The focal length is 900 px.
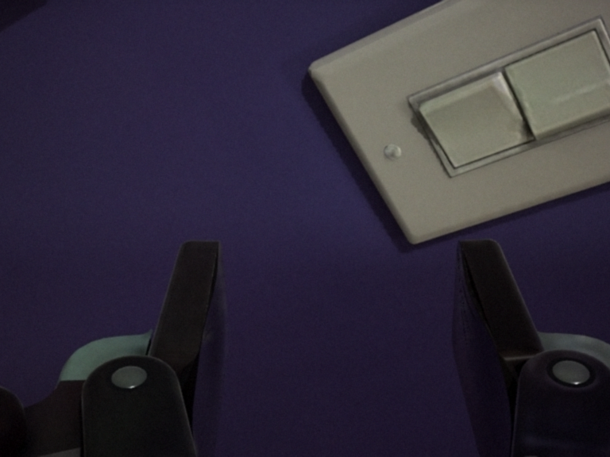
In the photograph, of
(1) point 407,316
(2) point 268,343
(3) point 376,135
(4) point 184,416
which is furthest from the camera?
(2) point 268,343

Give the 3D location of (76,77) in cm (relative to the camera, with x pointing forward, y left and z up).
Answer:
(35.1, 8.9, 5.9)

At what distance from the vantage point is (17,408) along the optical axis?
0.349ft

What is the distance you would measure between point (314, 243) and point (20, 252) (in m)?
0.143

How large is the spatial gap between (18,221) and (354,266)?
6.04 inches

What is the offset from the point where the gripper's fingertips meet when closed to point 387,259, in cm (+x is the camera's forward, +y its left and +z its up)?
(20.1, -2.7, -0.2)

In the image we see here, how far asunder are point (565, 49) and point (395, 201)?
8.4cm

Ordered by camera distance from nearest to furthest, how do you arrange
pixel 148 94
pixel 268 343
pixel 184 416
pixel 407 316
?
pixel 184 416 → pixel 148 94 → pixel 407 316 → pixel 268 343

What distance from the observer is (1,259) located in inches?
16.47

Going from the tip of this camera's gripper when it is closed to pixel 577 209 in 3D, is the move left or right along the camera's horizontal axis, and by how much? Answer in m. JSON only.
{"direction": "right", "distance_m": 0.092}

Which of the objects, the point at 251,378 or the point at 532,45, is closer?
the point at 532,45

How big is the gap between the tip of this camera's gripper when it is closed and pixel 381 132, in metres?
0.167

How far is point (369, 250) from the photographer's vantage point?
1.176 feet

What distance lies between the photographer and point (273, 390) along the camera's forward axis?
0.418 metres

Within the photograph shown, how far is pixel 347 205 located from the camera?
0.349m

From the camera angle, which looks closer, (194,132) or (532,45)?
(532,45)

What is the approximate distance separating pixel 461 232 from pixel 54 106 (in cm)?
16.9

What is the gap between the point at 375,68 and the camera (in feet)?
0.997

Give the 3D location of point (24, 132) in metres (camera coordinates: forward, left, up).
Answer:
(0.373, 0.116, 0.040)

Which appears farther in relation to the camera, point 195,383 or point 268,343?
point 268,343

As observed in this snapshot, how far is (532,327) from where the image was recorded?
12.4cm

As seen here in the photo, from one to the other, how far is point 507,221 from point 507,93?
0.061 m

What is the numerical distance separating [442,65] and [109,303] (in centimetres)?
20.0

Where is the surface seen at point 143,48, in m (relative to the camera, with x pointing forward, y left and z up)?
(0.335, 0.060, 0.067)

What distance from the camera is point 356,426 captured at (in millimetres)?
416

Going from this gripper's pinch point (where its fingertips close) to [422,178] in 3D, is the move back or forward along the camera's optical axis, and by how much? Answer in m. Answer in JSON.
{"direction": "forward", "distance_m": 0.166}

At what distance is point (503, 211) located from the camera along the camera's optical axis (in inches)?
12.67
